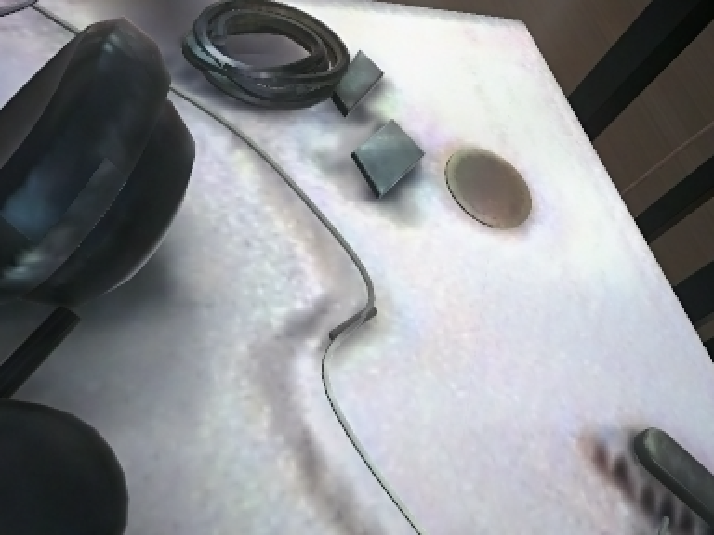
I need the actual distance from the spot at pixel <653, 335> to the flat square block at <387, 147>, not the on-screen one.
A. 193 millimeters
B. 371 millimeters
A.
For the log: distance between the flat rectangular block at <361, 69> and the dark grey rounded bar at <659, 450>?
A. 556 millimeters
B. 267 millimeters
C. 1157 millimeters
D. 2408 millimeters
B.
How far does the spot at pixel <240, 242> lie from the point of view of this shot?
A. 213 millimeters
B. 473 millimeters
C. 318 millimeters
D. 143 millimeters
C.
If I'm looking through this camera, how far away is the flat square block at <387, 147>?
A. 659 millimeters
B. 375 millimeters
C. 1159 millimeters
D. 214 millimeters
B.
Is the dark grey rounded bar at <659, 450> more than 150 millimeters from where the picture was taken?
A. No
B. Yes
B.
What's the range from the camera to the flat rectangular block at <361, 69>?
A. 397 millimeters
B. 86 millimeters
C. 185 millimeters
A.
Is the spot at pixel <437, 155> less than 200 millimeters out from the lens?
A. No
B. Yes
A.
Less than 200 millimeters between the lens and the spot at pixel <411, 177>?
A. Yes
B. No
B.
